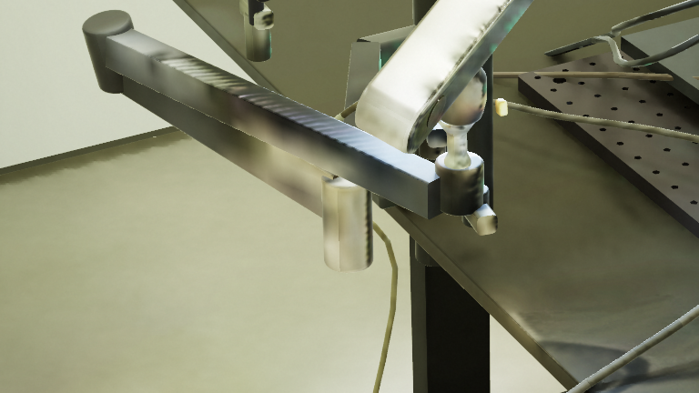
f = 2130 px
Of point (673,137) and point (140,338), which one is farther from the camera?

point (140,338)

How far is the cable at pixel (568,116) from where the picture was taken?

1.60 m

Find the depth of point (596,22).

1.82 m

how far is point (688,251) from the cable at pixel (568,116) in real life

0.16 m

I want to know how far point (630,228) is from the camera.

1.52 m

Checking: how far is point (350,170) from my camera right now?

1.20 m

How much more remote from the camera is point (310,358) than point (688,251)?

1.29 m

